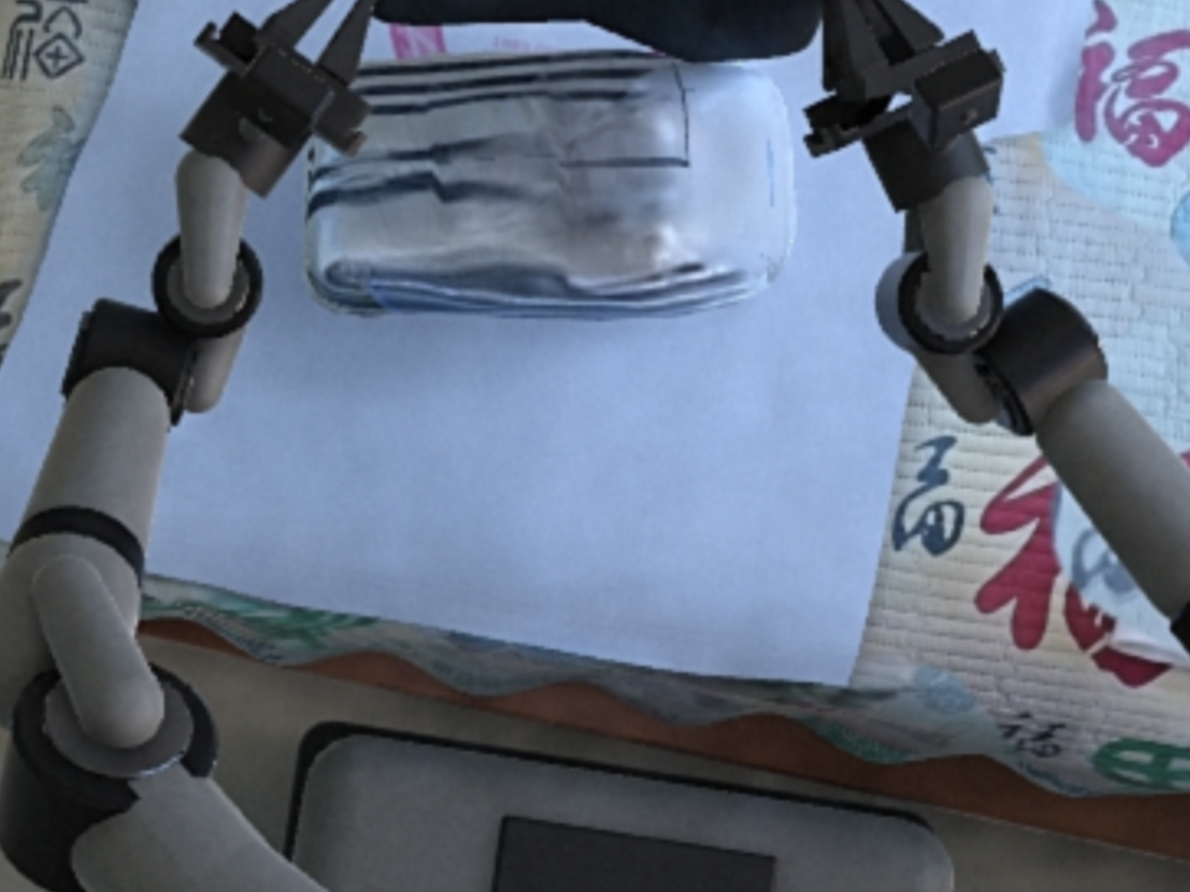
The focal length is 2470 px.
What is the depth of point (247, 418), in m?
1.554
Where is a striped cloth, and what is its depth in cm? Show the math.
Pixel: (457, 191)
Endpoints: (304, 185), (793, 185)
Size in pixels = 793 − 304 = 489 px
Actual size ≈ 30.0 cm
Depth = focal length × actual size / size in pixels = 2470 × 30.0 / 489 = 151.5 cm
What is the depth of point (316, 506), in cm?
155.3
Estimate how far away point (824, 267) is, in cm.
162.6
